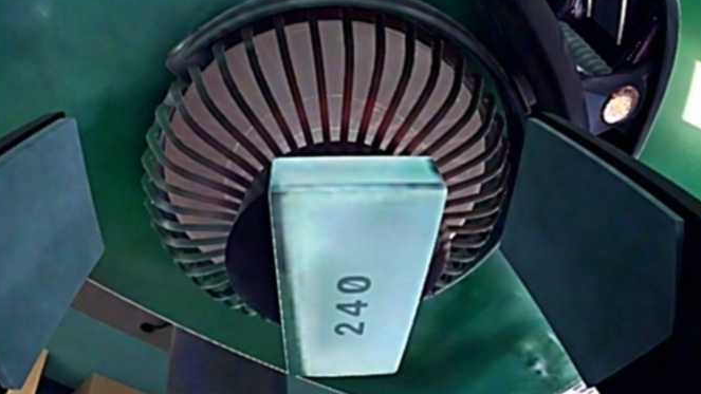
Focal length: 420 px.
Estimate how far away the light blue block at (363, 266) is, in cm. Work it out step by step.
Real size ~ 4.2 cm
Opposite edges: (276, 266), (428, 266)
Size in the image = 428 - 276 = 152 px
Depth = focal length * real size / size in the image = 420 * 4.2 / 152 = 11.6 cm
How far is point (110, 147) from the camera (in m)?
0.17
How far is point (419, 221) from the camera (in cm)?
9.9
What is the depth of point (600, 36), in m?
0.12
